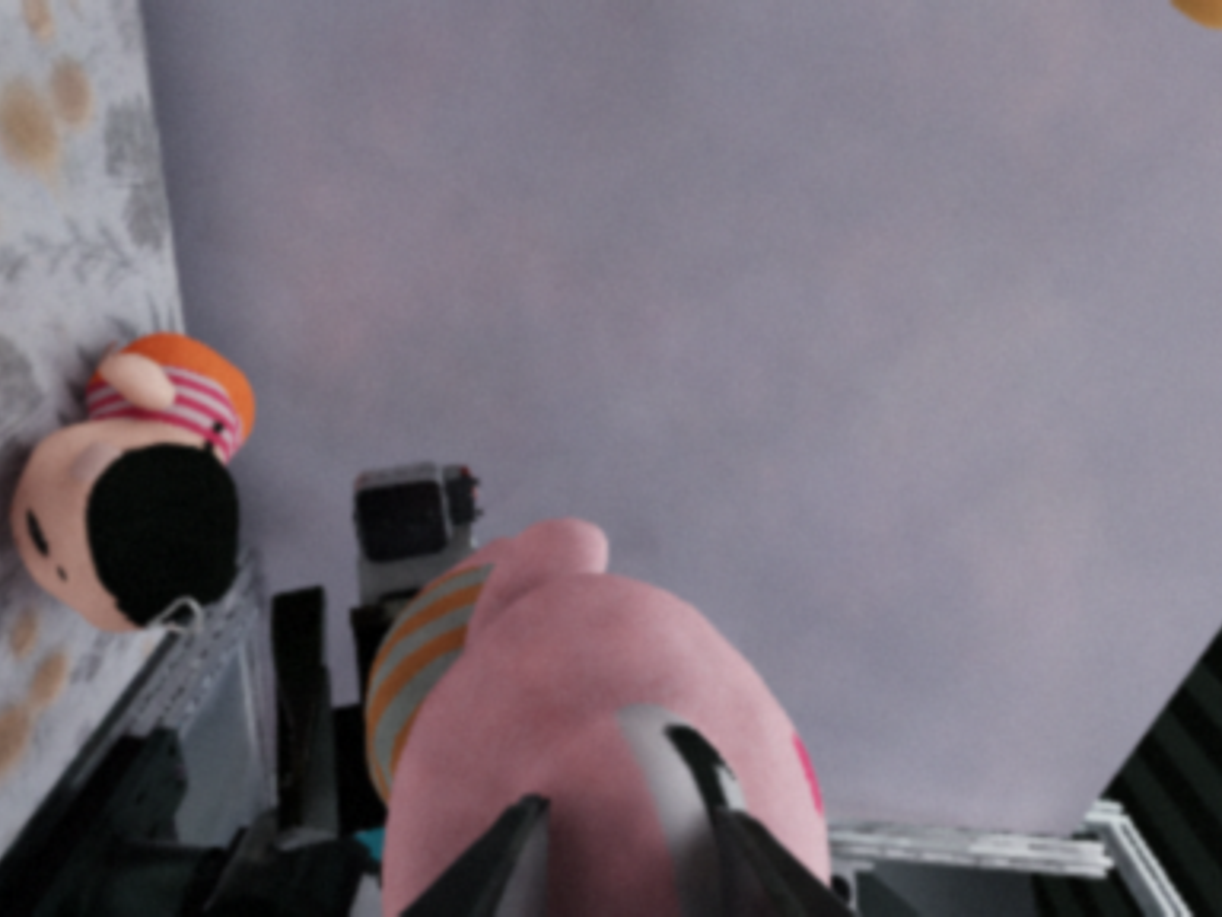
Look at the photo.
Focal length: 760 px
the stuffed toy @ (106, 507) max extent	6.2in.
